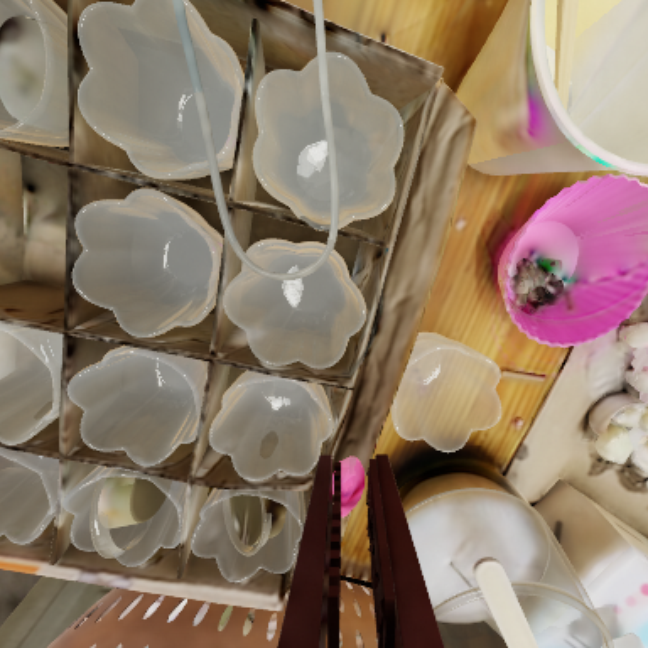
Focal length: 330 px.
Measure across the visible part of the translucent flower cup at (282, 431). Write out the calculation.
True size ≈ 5.0 cm
Edges: (214, 418), (325, 440)
Size in the image = √((325 − 214)² + (440 − 418)²) = 113 px
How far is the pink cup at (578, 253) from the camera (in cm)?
16.6
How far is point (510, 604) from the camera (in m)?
0.12
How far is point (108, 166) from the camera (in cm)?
13.5
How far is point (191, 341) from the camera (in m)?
0.14
